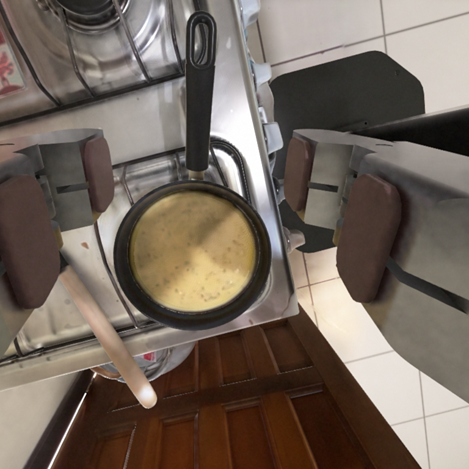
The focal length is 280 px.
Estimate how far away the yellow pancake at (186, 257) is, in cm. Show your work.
Physical size ~ 12.2 cm
Edges: (147, 297), (238, 206)
Size in pixels = sqrt((238 - 147)**2 + (297 - 206)**2) = 129 px
Depth = focal length * physical size / size in pixels = 280 * 12.2 / 129 = 26.5 cm
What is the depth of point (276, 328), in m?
1.036
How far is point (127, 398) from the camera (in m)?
0.860
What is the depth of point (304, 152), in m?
0.111
